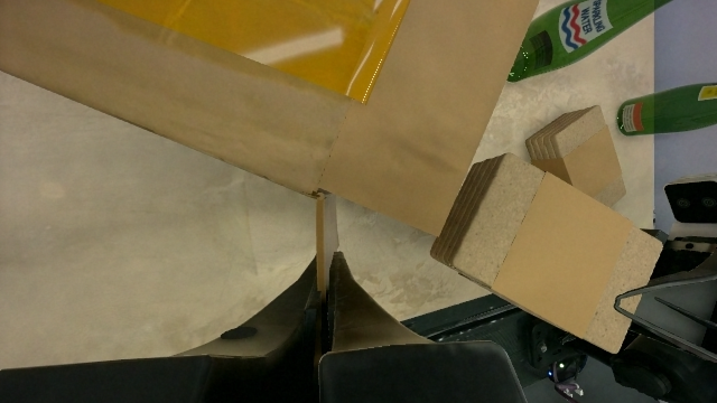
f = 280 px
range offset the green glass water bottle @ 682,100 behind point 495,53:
11.2 inches
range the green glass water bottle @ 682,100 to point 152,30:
23.8 inches
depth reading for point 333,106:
3.4 inches
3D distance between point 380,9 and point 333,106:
1.3 inches
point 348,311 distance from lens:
3.0 inches
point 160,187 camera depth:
10.9 inches
